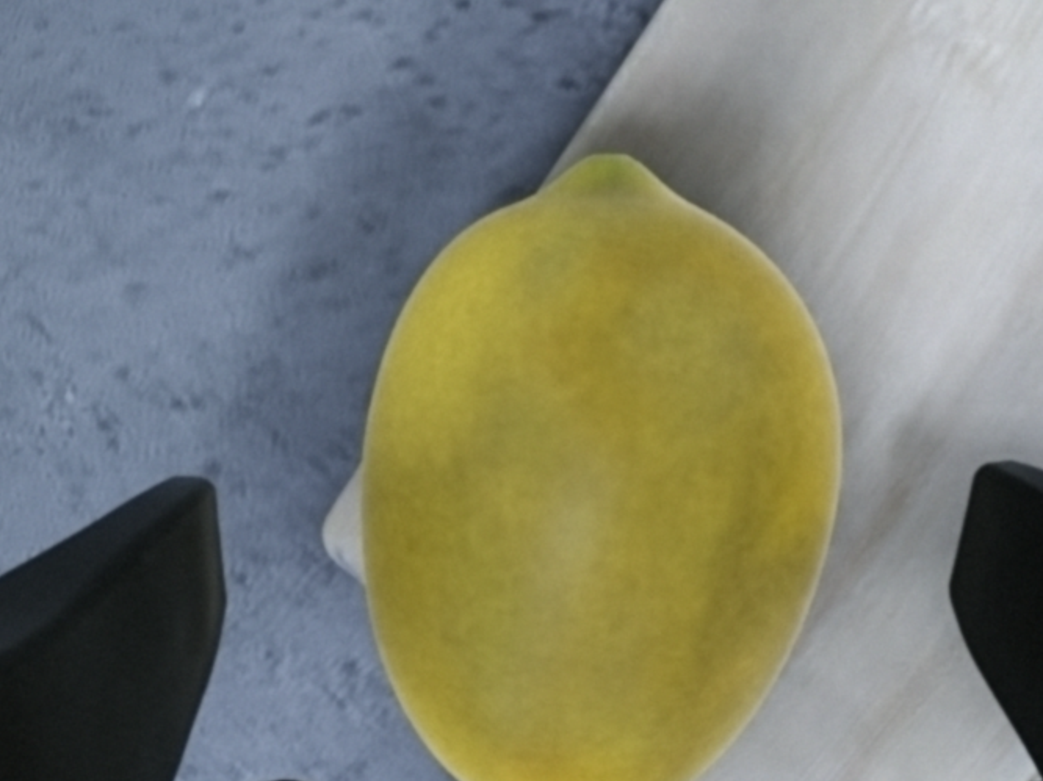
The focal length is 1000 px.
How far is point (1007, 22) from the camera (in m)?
0.147
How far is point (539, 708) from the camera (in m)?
0.099
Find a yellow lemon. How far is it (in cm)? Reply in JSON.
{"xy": [680, 432], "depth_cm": 9.8}
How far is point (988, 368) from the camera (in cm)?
14.4
